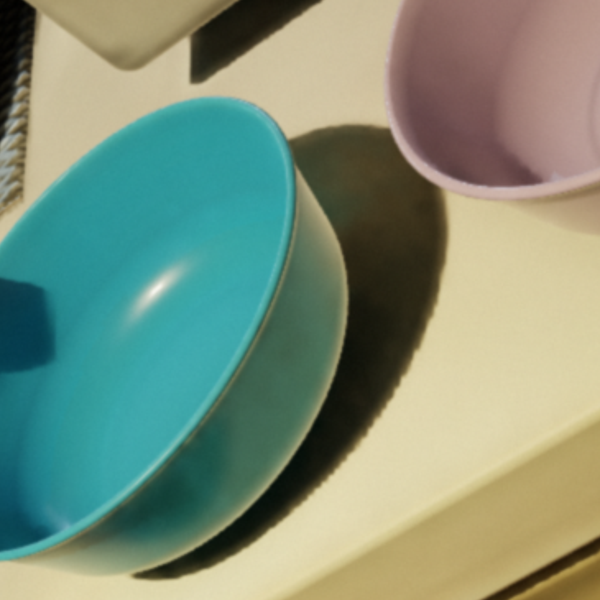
### Estimate how far from the lens the blue bowl near (x=156, y=424) is. Use a full sentence.
The blue bowl near (x=156, y=424) has a depth from the camera of 44.4 centimetres.

### How far back from the lens is pixel (x=387, y=180)? Use a full sentence.
From the viewpoint of this photo, pixel (x=387, y=180) is 44.2 centimetres away.

### What is the direct line distance between pixel (x=544, y=327) and the blue bowl near (x=156, y=424)? Use a full sentence.
The direct distance between pixel (x=544, y=327) and the blue bowl near (x=156, y=424) works out to 10.9 centimetres.

### In terms of distance from the camera, does pixel (x=189, y=53) exceed pixel (x=339, y=324)? Reply YES or NO.
YES

### How much extra distance from the camera does pixel (x=23, y=198) have compared with pixel (x=398, y=549)? Use a full sentence.
Pixel (x=23, y=198) is farther from the camera than pixel (x=398, y=549) by 18.4 centimetres.

### Judge whether pixel (x=548, y=161) lies more than 60 centimetres away from the camera. Reply YES or NO.
NO

### How far away from the viewer does pixel (x=544, y=327) sit? Use a full sentence.
Seen from the camera, pixel (x=544, y=327) lies at a depth of 37.7 centimetres.

